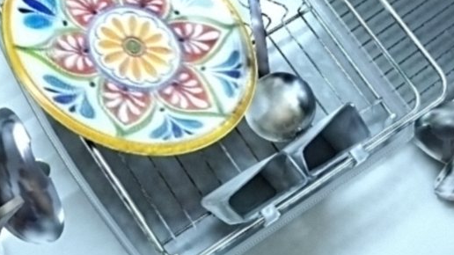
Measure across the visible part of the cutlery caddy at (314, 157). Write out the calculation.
Real size ≈ 16.5 cm
Edges: (222, 220), (365, 124)
Size in pixels = √((365 - 222)² + (220 - 124)²) = 172 px
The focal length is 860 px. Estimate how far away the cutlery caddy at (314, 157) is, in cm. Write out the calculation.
Distance = focal length · real size / size in pixels = 860 · 16.5 / 172 = 82.5 cm
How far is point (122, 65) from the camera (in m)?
0.85
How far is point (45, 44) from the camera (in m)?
0.82
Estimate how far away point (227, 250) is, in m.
0.89
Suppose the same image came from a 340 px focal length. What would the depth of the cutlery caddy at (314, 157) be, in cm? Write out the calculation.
Distance = focal length · real size / size in pixels = 340 · 16.5 / 172 = 32.6 cm
